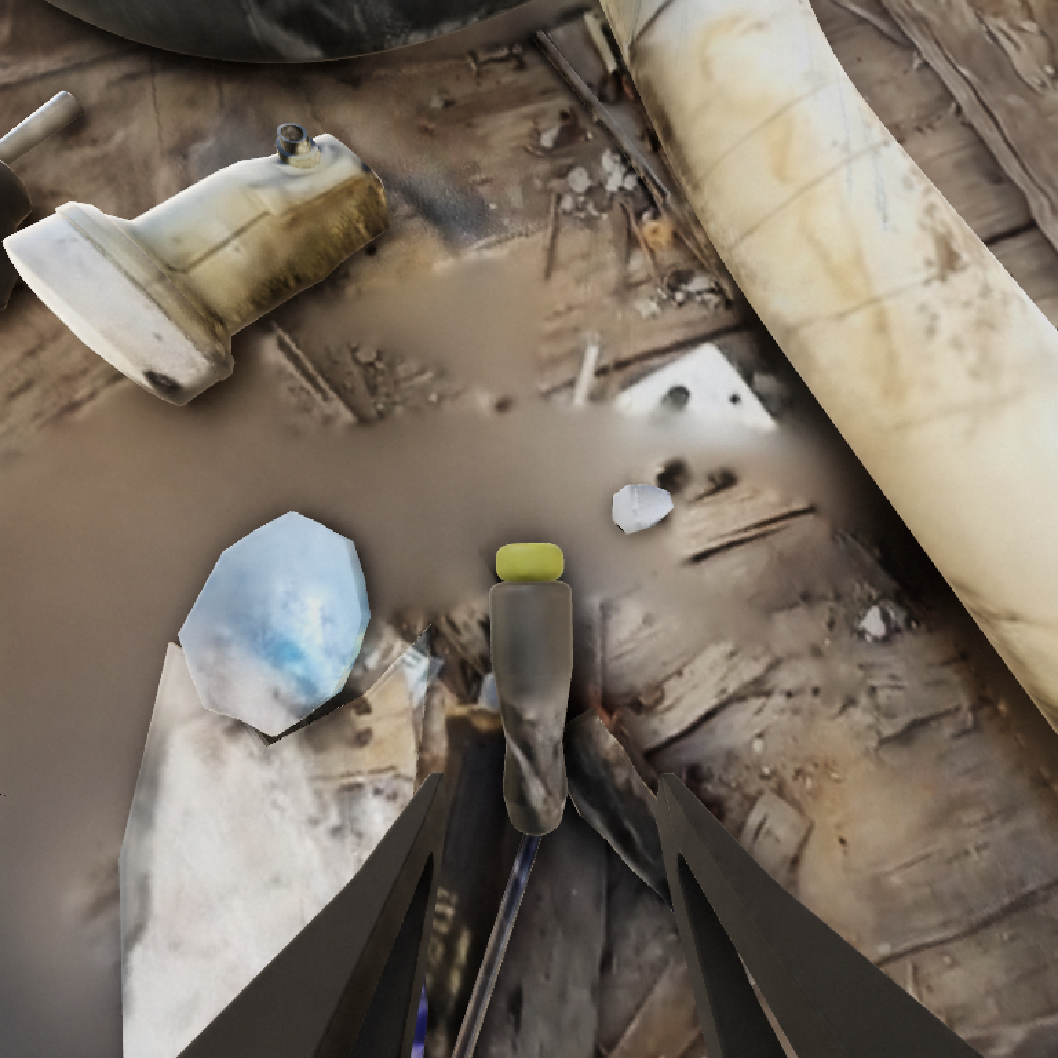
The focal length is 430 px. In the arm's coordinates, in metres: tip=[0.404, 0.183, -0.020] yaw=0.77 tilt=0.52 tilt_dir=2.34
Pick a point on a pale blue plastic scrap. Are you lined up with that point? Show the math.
Pale blue plastic scrap: at (270, 644)
Going straight down, the gripper lands at: (545, 746)
Offset right in the image: about -0.095 m
Offset up in the image: about 0.030 m
Image right, in the arm's axes = (cos(yaw), sin(yaw)) = (cos(0.77), sin(0.77)) = (0.718, 0.696)
Image up, in the arm's axes = (-sin(yaw), cos(yaw)) = (-0.696, 0.718)
Move = offset right * image right + offset up * image up = -0.095 * (0.718, 0.696) + 0.030 * (-0.696, 0.718) = (-0.089, -0.045) m
Goal = tip + move = (0.404, 0.183) + (-0.089, -0.045) = (0.315, 0.138) m
Distance to move = sqrt((-0.089)^2 + (-0.045)^2) = 0.100 m
Lined up (within 0.02 m)? 0.100 >= 0.02, so no
